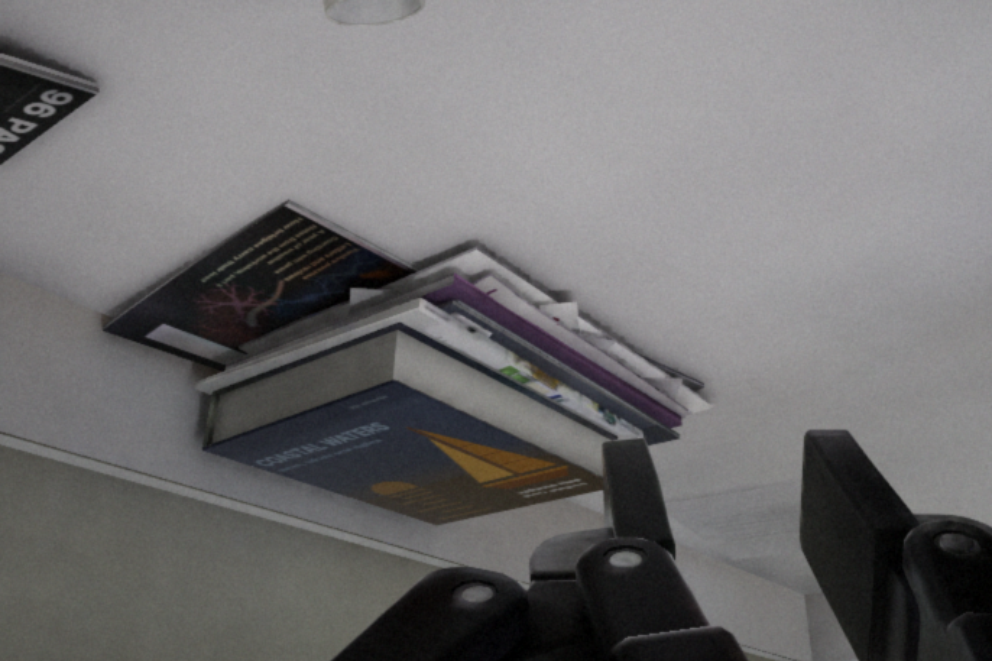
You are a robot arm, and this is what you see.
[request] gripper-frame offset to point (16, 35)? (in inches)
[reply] Left: 10.3 inches, up: 2.6 inches, forward: 13.4 inches
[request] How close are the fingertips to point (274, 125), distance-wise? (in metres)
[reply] 0.420 metres
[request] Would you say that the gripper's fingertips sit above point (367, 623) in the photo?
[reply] Yes
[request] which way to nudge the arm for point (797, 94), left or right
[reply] Right
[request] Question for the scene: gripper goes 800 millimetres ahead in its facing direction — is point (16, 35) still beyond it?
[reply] No
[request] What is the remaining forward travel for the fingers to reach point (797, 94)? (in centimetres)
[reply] 36.9 centimetres
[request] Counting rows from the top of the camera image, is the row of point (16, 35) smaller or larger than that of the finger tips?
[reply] Smaller
